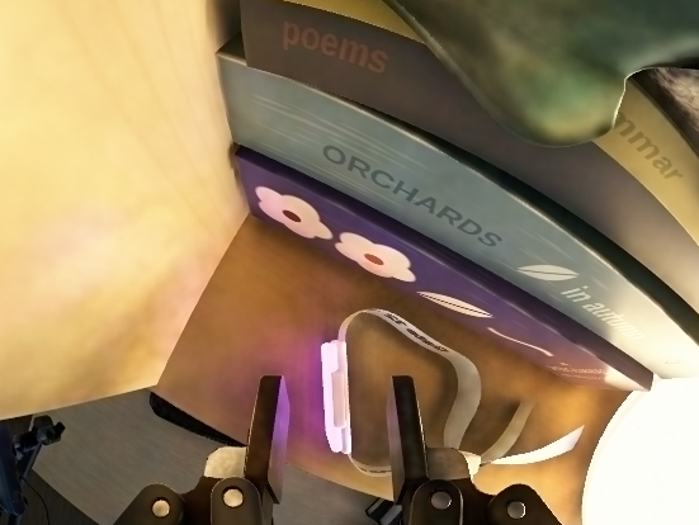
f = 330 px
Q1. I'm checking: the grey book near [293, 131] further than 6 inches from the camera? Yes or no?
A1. No.

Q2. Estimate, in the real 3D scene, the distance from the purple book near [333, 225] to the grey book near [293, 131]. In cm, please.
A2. About 3.8 centimetres apart.

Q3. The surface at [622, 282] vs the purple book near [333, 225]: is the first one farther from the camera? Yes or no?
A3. No.

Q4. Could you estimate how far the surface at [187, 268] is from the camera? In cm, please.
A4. I'd say 10.2 centimetres.

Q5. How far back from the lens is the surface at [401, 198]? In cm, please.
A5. 8.0 centimetres or so.

